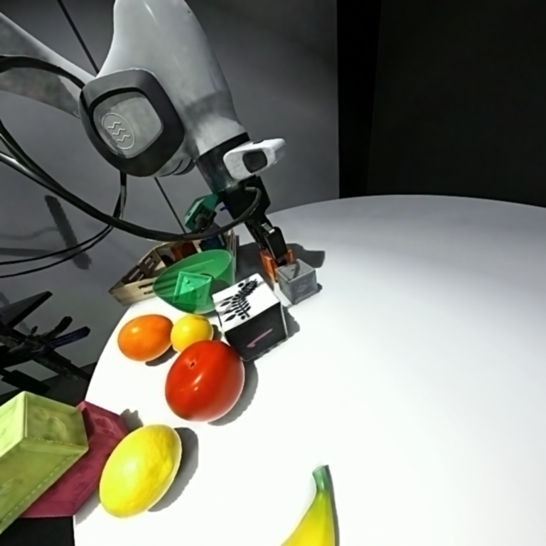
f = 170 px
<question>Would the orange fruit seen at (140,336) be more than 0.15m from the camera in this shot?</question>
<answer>yes</answer>
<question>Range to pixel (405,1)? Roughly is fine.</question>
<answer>~0.61m</answer>
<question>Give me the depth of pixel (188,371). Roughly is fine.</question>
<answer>~0.16m</answer>
